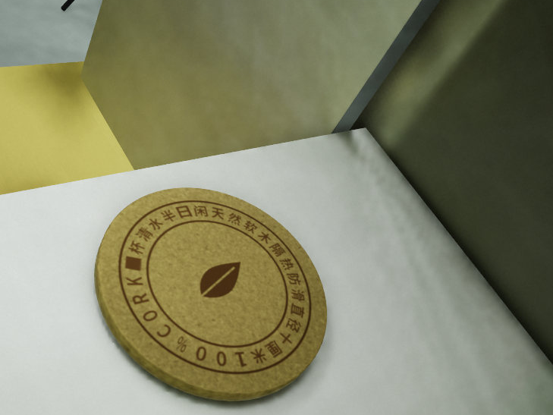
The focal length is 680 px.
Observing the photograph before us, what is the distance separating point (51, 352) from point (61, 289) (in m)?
0.03

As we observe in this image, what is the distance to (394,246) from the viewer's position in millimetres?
350

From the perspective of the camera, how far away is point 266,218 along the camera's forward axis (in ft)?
1.03

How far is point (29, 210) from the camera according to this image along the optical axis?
0.884 feet

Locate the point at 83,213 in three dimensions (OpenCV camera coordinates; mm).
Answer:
(-79, 2, 279)

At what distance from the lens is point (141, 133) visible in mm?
553

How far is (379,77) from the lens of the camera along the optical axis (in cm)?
36.9

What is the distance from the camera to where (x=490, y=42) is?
0.34 meters

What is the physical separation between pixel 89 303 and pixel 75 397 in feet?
0.12

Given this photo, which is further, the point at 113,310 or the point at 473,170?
the point at 473,170

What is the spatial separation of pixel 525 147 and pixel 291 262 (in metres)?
0.13

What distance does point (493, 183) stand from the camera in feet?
1.15

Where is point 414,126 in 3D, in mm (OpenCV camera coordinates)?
(77, -45, 380)

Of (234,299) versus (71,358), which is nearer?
(71,358)

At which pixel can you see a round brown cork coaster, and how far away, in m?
(214, 336), 0.261 m

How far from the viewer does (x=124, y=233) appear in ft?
0.90

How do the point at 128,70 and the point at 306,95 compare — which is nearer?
the point at 306,95

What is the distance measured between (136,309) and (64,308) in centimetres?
2.6
